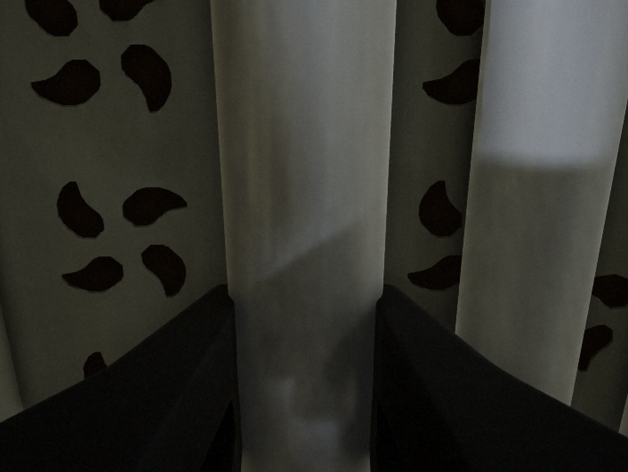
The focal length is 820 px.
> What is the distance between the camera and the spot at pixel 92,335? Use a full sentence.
In camera coordinates, the spot at pixel 92,335 has a depth of 12.6 cm.
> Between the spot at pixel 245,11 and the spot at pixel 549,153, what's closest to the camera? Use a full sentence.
Between the spot at pixel 245,11 and the spot at pixel 549,153, the one more in the foreground is the spot at pixel 245,11.
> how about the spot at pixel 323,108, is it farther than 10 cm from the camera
Nope
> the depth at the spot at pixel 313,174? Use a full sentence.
Relative to the camera, the spot at pixel 313,174 sits at a depth of 7.5 cm.
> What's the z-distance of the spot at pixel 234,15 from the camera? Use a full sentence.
The spot at pixel 234,15 is at a depth of 7.0 cm.
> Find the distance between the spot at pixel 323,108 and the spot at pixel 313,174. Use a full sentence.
The 3D distance between the spot at pixel 323,108 and the spot at pixel 313,174 comes to 0.6 cm.
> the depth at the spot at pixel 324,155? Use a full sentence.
From the lens, the spot at pixel 324,155 is about 7.4 cm away.
